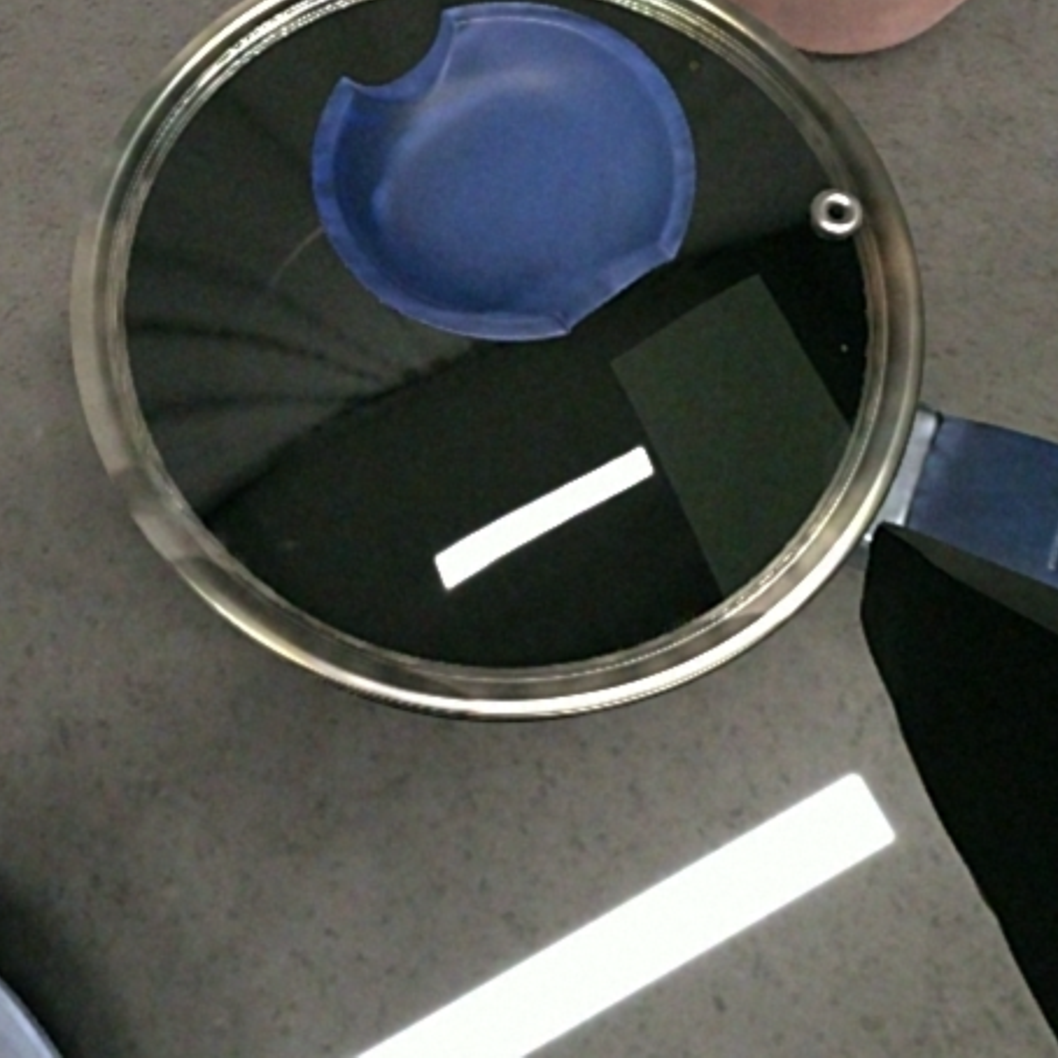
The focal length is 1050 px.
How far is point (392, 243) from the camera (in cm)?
17.2
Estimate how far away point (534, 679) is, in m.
0.191
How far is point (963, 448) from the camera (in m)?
0.214
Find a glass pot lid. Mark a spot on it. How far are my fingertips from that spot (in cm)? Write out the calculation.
Where the fingertips would meet: at (395, 586), depth ~ 9.6 cm
Glass pot lid: at (436, 238), depth ~ 17.5 cm
Forward = object depth - fingertip depth = 17.5 - 9.6 = 7.9 cm
Right of the fingertips ~ 0.4 cm
Down from the fingertips ~ -4.3 cm
Distance = sqrt(forward**2 + right**2 + down**2) = sqrt(7.9**2 + 0.4**2 + (-4.3)**2) = 9.0 cm
